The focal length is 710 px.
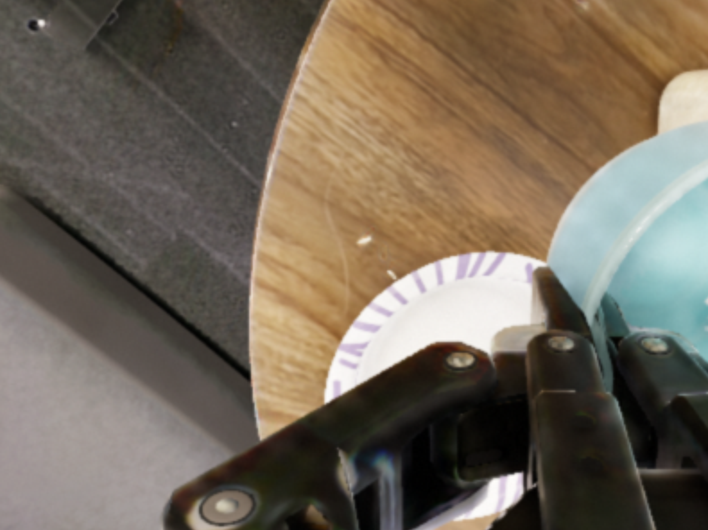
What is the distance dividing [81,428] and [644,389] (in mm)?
1161

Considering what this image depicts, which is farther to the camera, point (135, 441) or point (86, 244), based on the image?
point (86, 244)

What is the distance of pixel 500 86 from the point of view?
0.337 meters

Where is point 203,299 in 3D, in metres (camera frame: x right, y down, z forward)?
(-0.301, 0.069, 1.502)

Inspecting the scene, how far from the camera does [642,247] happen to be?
19.4 centimetres

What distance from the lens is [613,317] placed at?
0.447 ft

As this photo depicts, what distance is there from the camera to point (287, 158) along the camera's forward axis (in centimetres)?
33.6

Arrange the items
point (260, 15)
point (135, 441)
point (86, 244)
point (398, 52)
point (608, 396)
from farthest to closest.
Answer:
1. point (86, 244)
2. point (260, 15)
3. point (135, 441)
4. point (398, 52)
5. point (608, 396)

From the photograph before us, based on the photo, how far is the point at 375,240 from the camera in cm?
35.6

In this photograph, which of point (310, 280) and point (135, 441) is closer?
point (310, 280)

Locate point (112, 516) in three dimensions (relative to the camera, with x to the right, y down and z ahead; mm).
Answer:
(-380, 399, 1215)

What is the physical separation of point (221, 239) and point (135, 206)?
0.557 ft

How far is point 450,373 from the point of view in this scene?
11.6 cm

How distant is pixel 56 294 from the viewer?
1163mm

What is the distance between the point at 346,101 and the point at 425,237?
79mm

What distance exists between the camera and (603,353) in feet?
0.426

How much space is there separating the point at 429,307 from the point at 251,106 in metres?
1.082

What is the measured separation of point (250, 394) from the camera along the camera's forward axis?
1454 mm

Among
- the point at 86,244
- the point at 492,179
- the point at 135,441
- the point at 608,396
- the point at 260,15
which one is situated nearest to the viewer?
the point at 608,396

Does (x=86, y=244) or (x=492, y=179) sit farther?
(x=86, y=244)

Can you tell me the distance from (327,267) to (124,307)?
3.353 feet

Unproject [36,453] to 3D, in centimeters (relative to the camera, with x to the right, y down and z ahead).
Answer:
(-47.3, 28.3, 115.8)

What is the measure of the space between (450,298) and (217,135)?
1095 mm
